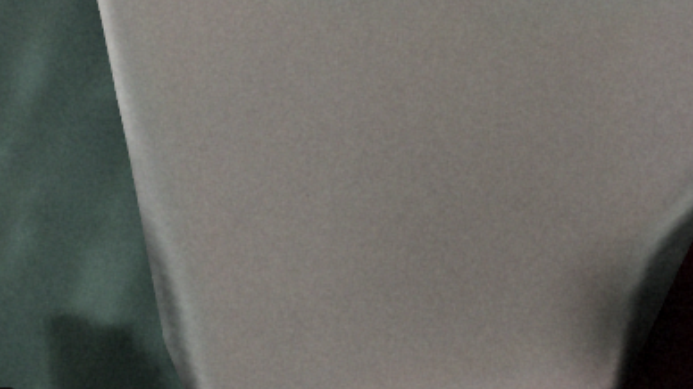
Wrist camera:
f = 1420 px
In camera coordinates, the point at column 172, row 200 has a depth of 0.122 metres.
The white curved fabric scrap @ column 392, row 197 is at a depth of 0.124 metres.
The z-distance from the camera to the point at column 361, row 236 is 0.126 metres.
As the crow flies, the white curved fabric scrap @ column 392, row 197 to the point at column 25, row 86 is 0.033 metres.
The distance from the camera to the point at column 302, row 0 is 0.114 metres.
